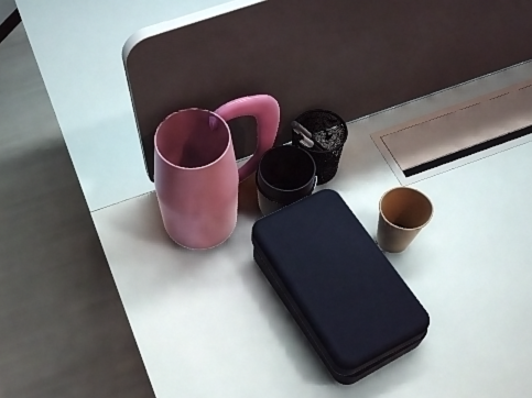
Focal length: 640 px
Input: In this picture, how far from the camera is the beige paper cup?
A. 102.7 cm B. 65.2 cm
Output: A. 102.7 cm
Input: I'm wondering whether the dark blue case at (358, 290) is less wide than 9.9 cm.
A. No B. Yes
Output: A. No
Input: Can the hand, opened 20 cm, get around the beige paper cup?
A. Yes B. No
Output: A. Yes
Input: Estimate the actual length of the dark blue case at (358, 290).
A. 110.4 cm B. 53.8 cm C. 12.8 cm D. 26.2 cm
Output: D. 26.2 cm
